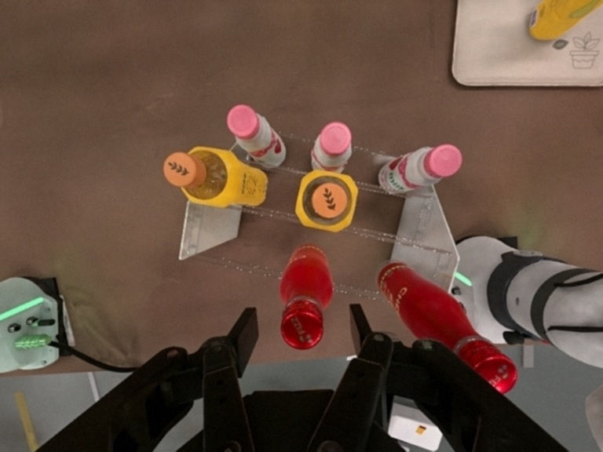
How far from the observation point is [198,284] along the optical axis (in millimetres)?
536

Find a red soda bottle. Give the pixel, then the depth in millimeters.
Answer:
(427, 302), 195 millimeters

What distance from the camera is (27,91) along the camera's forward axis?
1.701 ft

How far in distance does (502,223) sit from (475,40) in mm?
367

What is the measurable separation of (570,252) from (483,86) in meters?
0.386

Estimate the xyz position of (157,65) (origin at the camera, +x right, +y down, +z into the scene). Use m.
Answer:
(-0.309, -0.345, 0.496)

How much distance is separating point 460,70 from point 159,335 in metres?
0.874

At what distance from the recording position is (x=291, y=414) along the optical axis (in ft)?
0.237

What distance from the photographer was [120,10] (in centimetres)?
49.0

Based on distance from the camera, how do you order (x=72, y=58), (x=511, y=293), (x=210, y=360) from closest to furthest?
(x=210, y=360)
(x=511, y=293)
(x=72, y=58)

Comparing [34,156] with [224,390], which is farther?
[34,156]

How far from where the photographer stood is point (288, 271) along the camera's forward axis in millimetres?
204

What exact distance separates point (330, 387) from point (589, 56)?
1.559 meters

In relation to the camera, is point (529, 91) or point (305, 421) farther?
point (529, 91)

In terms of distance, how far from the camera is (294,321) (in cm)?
13.9

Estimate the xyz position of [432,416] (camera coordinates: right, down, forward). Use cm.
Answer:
(5.1, 7.5, 9.1)

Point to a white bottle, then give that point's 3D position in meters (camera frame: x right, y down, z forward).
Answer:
[396, 172], at (0.158, -0.089, 0.382)

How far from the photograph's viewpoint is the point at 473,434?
77mm

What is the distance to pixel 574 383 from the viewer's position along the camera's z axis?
4.011 feet

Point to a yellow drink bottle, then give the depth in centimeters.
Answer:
(217, 184), 23.1 centimeters
